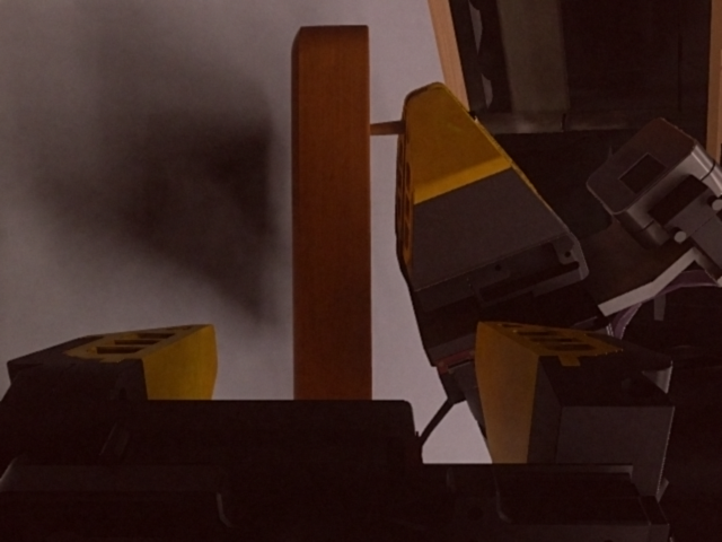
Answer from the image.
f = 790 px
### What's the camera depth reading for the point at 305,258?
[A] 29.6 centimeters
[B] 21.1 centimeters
[B] 21.1 centimeters

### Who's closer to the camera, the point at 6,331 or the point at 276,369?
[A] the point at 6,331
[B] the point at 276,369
[A] the point at 6,331

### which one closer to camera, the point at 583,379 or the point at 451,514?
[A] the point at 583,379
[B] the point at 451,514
[B] the point at 451,514

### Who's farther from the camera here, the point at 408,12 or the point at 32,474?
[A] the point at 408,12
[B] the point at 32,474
[A] the point at 408,12

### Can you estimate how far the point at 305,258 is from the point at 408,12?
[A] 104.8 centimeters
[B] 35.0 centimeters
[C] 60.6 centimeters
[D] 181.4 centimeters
[B] 35.0 centimeters

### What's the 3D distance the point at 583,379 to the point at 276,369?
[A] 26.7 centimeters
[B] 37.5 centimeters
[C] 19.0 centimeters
[A] 26.7 centimeters

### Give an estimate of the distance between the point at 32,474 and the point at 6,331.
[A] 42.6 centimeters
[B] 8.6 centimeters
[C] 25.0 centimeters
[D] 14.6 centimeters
[D] 14.6 centimeters

